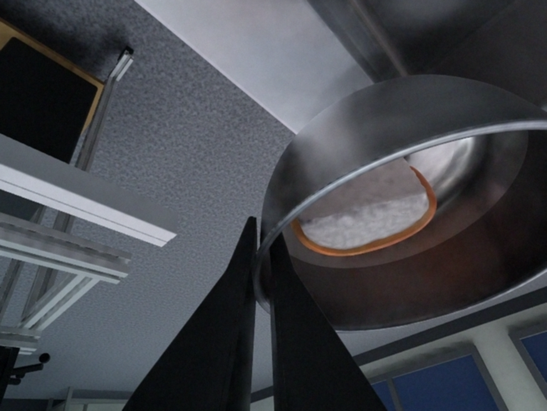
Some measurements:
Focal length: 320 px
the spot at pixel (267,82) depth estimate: 158 millimetres
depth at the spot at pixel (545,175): 119 millimetres
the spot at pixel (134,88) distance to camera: 813 millimetres
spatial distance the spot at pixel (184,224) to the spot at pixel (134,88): 573 millimetres
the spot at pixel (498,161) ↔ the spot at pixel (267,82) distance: 108 millimetres
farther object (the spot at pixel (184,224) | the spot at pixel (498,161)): the spot at pixel (184,224)
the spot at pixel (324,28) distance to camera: 143 millimetres
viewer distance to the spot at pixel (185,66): 788 millimetres
